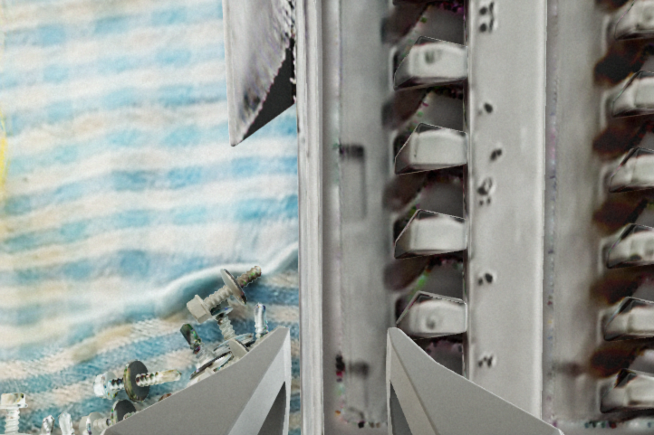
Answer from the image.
> Would you need to slide right to line up with the roofing screw near x=103, y=385?
A: Yes
B: No
B
> the spot at pixel x=298, y=139 relative to the jaws, all three axes please
A: 11 millimeters to the left, 41 millimeters down and 40 millimeters forward
B: 11 millimeters to the left, 41 millimeters up and 40 millimeters forward
B
> Gripper needs to go left or right to reach the spot at pixel x=650, y=55?
A: left
B: right
B
> left or right to line up w/ the spot at pixel x=175, y=61?
A: left
B: right
A
> In the approach direction, what's the distance between the fingertips and the roofing screw near x=103, y=385?
A: 15 millimeters
B: 32 millimeters
C: 7 millimeters
B
> Determine the axial distance between the fingertips and the spot at pixel x=650, y=55.
A: 94 millimeters
B: 66 millimeters
B
